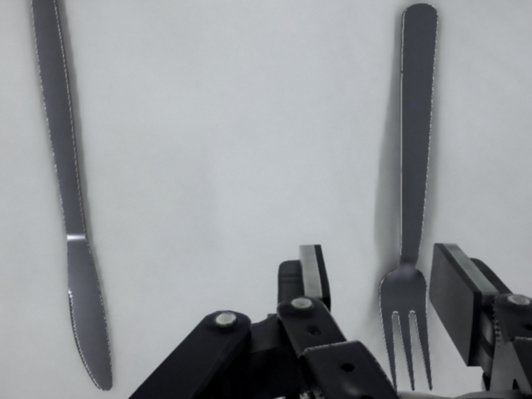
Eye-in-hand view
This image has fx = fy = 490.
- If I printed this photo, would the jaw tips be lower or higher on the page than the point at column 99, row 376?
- In the photo, the jaw tips appear higher than the point at column 99, row 376.
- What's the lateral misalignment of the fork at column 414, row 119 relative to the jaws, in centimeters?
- 3.1 centimeters to the right, more or less.
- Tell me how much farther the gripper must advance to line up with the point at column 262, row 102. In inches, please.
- About 3.3 inches.
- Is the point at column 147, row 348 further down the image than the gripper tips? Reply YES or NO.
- YES.
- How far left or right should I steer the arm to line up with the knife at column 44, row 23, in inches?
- Approximately 5.3 inches to the left.
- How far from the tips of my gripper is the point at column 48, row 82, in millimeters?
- 167 millimeters, roughly.
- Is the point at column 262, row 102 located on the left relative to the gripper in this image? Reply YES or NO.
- YES
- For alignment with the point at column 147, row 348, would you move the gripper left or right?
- For the point at column 147, row 348, it's left.
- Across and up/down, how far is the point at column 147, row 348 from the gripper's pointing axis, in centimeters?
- Shift 10.4 centimeters to the left and 8.6 centimeters down.
